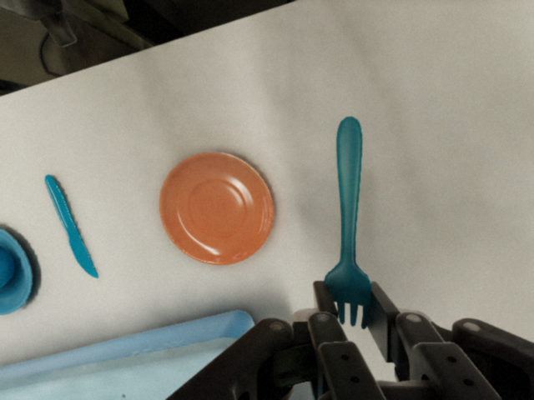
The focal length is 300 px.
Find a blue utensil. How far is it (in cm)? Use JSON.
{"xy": [68, 222], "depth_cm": 28.5}
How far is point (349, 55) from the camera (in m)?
0.229
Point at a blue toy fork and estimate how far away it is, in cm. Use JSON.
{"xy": [345, 279], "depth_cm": 15.2}
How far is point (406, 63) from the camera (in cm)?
22.4
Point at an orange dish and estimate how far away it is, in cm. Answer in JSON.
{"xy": [196, 213], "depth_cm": 26.5}
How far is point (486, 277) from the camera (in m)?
0.246
